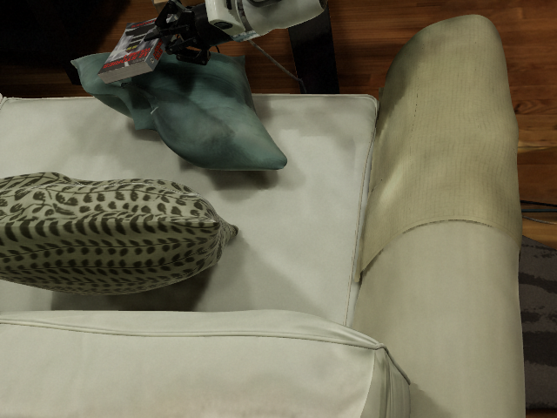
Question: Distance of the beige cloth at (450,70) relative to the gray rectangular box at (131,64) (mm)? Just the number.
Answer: 566

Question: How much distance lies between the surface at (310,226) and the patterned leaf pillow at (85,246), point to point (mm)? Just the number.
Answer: 500

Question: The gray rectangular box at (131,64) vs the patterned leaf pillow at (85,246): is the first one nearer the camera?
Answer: no

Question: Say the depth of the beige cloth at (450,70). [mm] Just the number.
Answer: 1184

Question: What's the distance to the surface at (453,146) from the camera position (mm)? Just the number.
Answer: 1067

